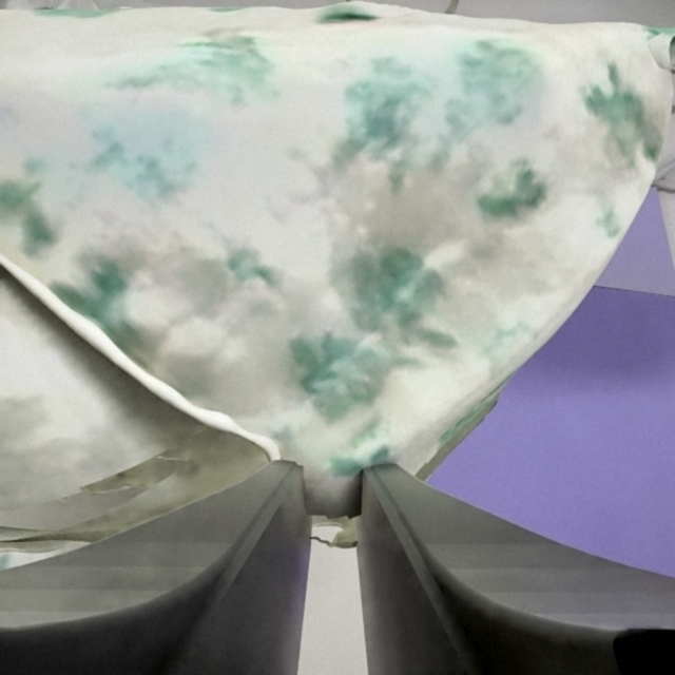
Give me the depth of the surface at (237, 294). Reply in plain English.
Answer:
Looks like 76 mm.
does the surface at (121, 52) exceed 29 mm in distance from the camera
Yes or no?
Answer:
yes
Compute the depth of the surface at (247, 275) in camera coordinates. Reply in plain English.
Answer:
75 mm, roughly.
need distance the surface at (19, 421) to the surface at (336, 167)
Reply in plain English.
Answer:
roughly 57 mm
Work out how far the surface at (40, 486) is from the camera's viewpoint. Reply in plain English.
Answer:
Its depth is about 84 mm.
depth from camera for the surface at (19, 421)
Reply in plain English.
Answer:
I'd say 77 mm.
